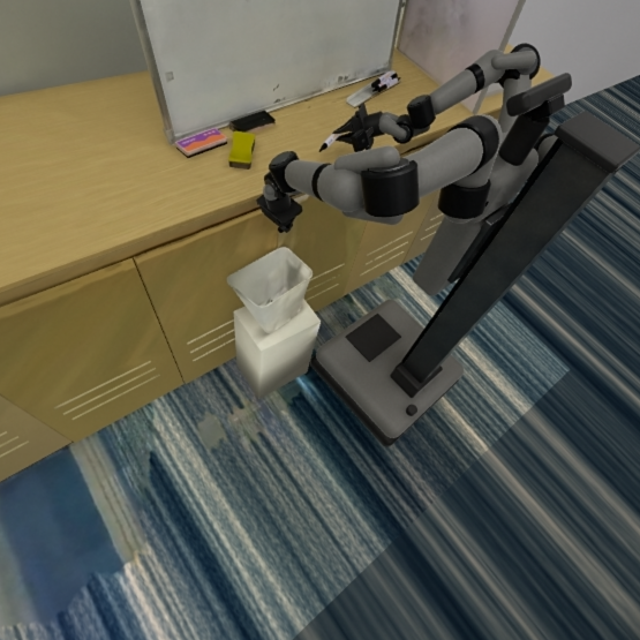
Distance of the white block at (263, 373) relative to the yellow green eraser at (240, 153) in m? 0.7m
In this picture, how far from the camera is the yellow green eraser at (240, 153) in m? 1.1m
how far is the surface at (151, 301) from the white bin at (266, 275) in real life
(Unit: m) 0.4m
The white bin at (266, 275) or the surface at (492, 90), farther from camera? the surface at (492, 90)
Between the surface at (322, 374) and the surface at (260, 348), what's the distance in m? 0.4m
